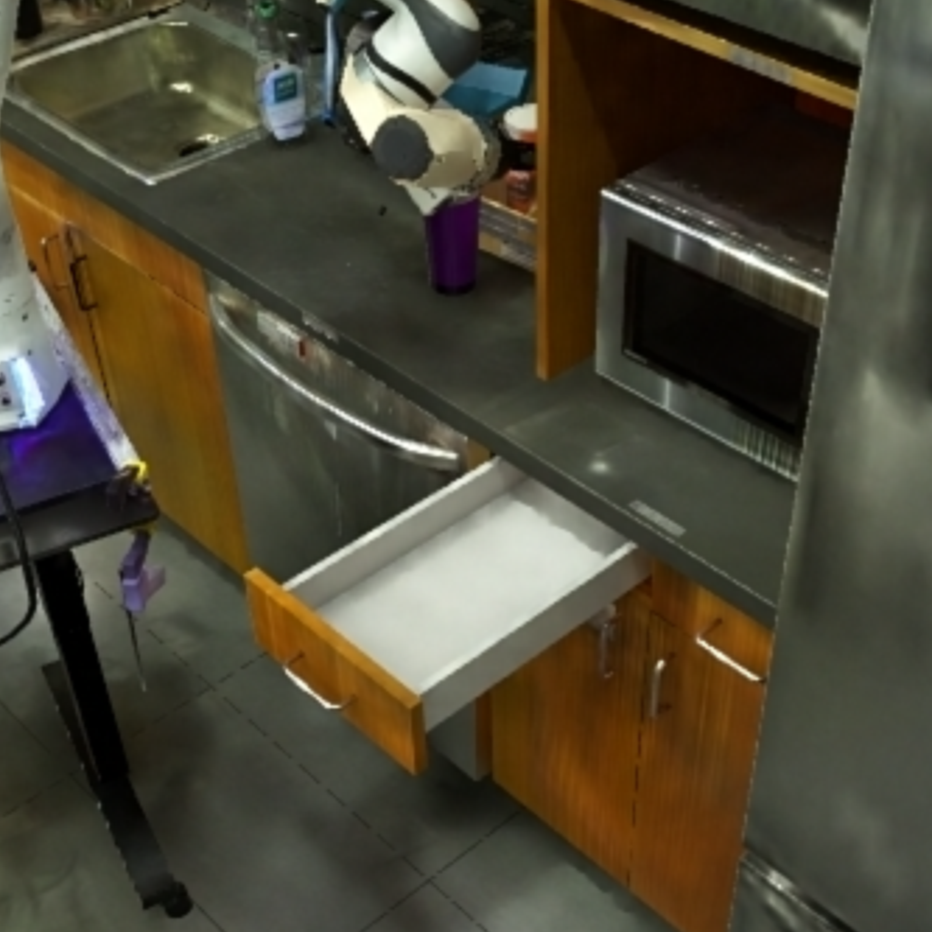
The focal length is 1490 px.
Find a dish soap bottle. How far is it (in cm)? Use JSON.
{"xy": [278, 88], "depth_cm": 234.6}
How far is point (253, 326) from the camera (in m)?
2.205
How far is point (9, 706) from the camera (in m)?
2.711
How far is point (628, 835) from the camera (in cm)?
218.3
